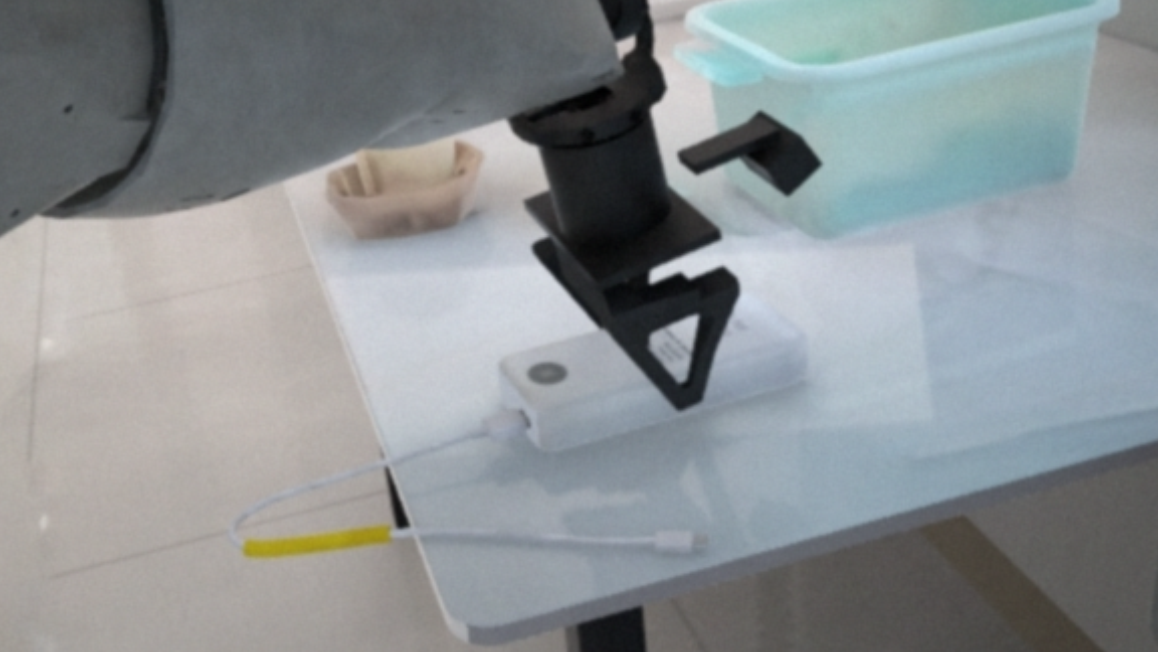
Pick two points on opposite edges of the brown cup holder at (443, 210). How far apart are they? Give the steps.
Real size ≈ 10.4 cm
Opposite edges: (335, 210), (478, 177)
Size in pixels = √((478 - 335)² + (210 - 177)²) = 147 px
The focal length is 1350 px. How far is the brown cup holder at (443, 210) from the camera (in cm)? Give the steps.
Distance from the camera = focal length × real size / size in pixels = 1350 × 10.4 / 147 = 95.5 cm
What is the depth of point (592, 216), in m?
0.65
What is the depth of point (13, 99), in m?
0.28
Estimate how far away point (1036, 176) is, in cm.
87.9
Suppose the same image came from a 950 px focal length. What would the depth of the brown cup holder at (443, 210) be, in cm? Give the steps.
Distance from the camera = focal length × real size / size in pixels = 950 × 10.4 / 147 = 67.2 cm
